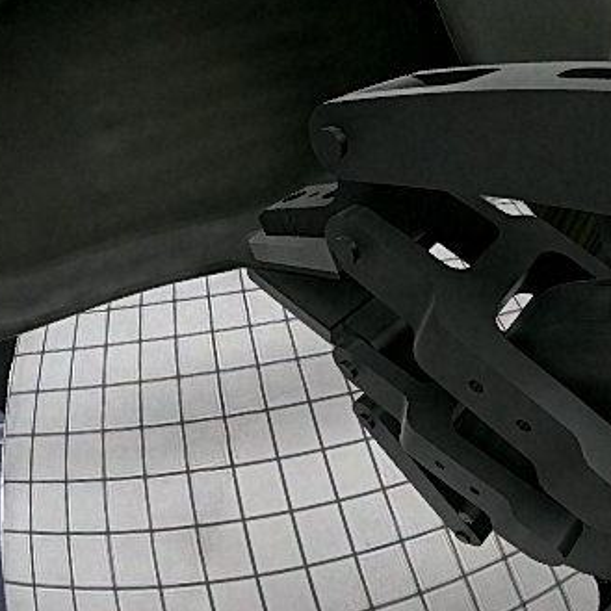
[INFO] the point at (322, 45) distance from viewpoint: 10 cm
[INFO] larger camera distance the point at (379, 101) or the point at (127, 509): The point at (127, 509)
[INFO] farther from camera (the point at (13, 296) vs the point at (342, 446)): The point at (342, 446)
[INFO] the point at (337, 34) z distance from camera: 10 cm
